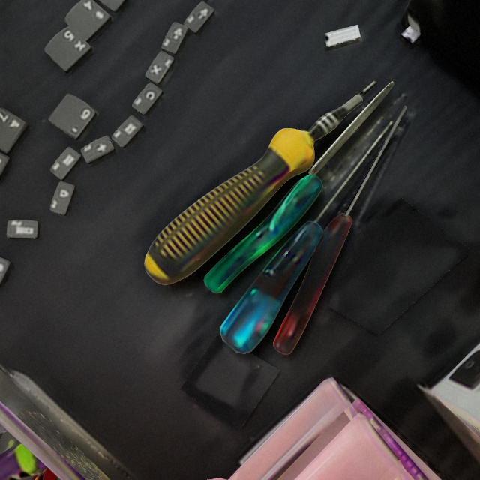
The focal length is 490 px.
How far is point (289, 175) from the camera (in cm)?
18.8
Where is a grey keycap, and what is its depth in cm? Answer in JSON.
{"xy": [68, 119], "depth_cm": 20.5}
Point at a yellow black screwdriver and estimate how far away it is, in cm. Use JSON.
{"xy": [206, 220], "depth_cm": 17.9}
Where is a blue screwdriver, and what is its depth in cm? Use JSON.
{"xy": [249, 323], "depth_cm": 17.9}
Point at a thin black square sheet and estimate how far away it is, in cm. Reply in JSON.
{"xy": [216, 380], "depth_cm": 19.1}
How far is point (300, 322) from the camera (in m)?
0.18
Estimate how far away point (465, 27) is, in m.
0.18
